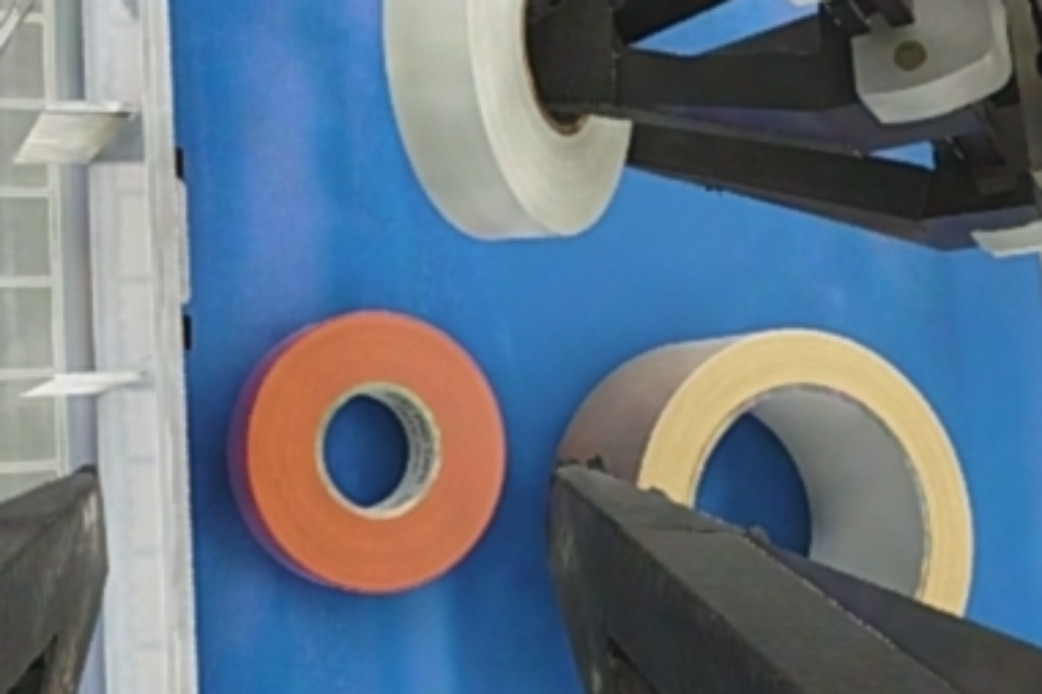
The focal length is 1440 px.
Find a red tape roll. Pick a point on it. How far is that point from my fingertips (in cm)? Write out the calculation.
Where the fingertips would meet: at (329, 494), depth ≈ 16.2 cm
Red tape roll: at (354, 542), depth ≈ 37.7 cm
Ahead = object depth - fingertip depth = 37.7 - 16.2 = 21.5 cm
Right of the fingertips ≈ 0.3 cm
Down from the fingertips ≈ 4.9 cm
Total distance = √(ahead² + right² + down²) = √(21.5² + 0.3² + 4.9²) = 22.1 cm
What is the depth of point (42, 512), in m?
0.14
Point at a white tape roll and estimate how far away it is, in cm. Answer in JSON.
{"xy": [474, 165], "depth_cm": 25.4}
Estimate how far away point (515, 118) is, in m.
0.26
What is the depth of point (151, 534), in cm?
31.5
